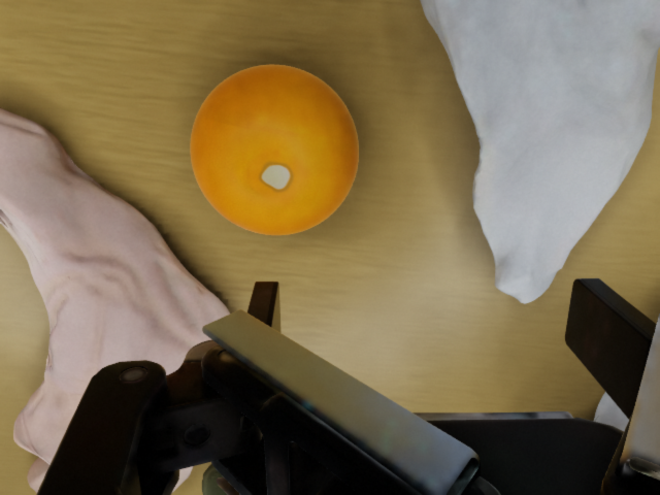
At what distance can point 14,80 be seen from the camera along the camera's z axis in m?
0.265

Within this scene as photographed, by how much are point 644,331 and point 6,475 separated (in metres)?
0.402

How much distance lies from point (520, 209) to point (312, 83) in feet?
0.357

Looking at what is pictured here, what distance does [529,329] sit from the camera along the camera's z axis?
0.311 m

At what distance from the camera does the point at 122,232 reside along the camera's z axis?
274 millimetres

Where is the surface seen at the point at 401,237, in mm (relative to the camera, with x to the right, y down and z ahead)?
(38, -5, 291)

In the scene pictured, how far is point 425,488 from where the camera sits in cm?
7.1

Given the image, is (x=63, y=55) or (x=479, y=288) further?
(x=479, y=288)

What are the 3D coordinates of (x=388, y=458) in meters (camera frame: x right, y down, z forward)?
(0.008, 0.029, 0.076)

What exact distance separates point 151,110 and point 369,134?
4.27 inches

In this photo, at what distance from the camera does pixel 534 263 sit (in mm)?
251

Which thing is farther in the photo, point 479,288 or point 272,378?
point 479,288

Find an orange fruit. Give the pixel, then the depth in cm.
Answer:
(287,117), 21.0 cm

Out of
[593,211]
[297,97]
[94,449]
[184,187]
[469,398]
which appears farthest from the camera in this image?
[469,398]

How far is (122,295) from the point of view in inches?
10.63

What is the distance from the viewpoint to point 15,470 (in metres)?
0.367

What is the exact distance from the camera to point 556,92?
20.6 cm
